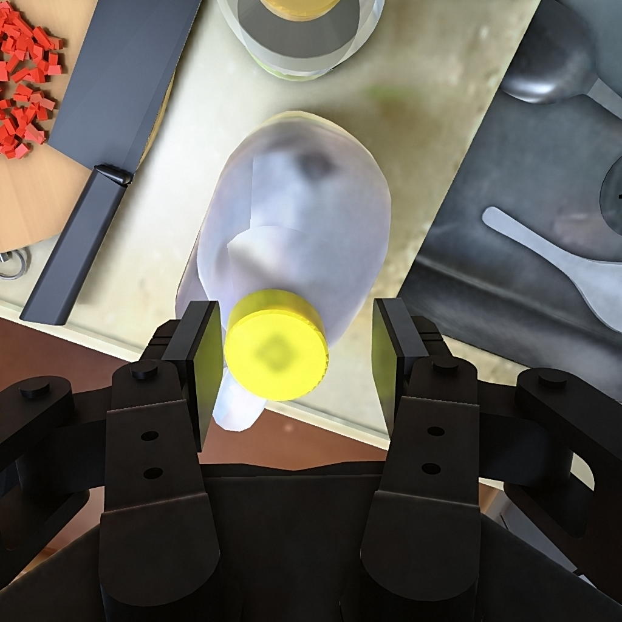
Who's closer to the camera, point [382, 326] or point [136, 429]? Point [136, 429] is nearer.
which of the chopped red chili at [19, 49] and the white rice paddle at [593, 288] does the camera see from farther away The white rice paddle is more distant.
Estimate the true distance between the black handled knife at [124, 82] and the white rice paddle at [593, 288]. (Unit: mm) roughly 561 mm
